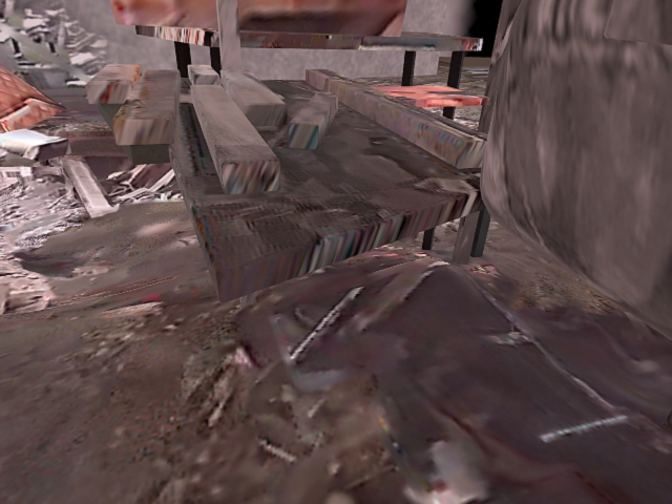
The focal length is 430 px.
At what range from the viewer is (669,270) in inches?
6.59

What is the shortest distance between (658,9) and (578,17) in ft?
0.22

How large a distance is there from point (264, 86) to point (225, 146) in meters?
0.32

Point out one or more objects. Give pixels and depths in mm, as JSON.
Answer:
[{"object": "sawn batten", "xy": [228, 127], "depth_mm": 412}]

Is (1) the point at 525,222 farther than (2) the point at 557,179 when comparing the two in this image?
Yes

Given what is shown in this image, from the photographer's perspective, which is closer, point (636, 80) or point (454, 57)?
point (636, 80)

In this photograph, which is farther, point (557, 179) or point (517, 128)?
point (517, 128)

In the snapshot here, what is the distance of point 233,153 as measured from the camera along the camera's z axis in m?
0.34

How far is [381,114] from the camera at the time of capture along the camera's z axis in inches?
21.61

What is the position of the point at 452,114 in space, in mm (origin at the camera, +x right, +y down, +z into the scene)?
(329, -389, 1234)

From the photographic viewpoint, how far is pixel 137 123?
1.393 feet

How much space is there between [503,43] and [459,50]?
0.19 metres

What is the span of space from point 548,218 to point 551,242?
13mm

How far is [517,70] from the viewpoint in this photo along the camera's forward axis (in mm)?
229

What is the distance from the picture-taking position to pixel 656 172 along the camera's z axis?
167 mm

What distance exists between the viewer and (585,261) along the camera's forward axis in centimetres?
20.7

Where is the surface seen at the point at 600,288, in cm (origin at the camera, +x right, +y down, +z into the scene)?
(12.7, 1.7, 20.9)

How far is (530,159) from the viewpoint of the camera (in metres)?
0.23
